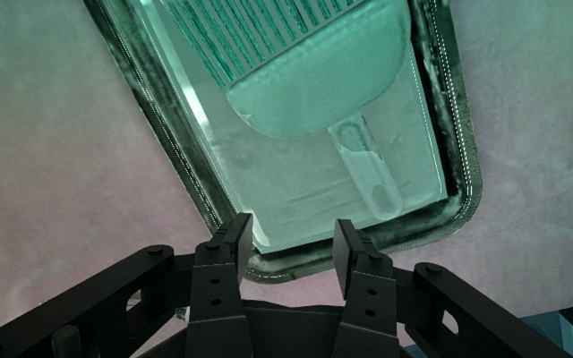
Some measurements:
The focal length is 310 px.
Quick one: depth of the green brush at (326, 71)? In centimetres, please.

18.7

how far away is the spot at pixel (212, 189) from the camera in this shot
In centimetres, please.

21.7

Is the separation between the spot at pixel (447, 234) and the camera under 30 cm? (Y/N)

Y

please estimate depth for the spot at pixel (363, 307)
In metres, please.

0.075

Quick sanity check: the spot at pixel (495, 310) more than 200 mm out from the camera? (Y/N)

N

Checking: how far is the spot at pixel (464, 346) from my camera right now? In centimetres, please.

8.4

